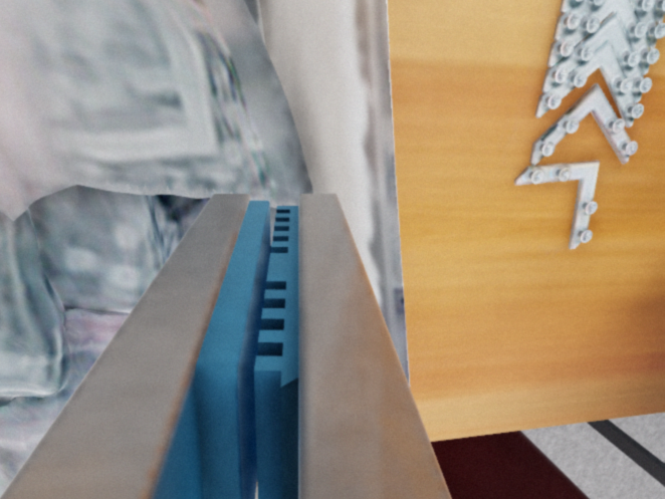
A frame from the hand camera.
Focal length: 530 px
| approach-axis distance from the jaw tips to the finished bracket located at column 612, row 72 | 16.9 centimetres |
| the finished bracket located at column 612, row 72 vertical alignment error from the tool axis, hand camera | 2.3 centimetres up |
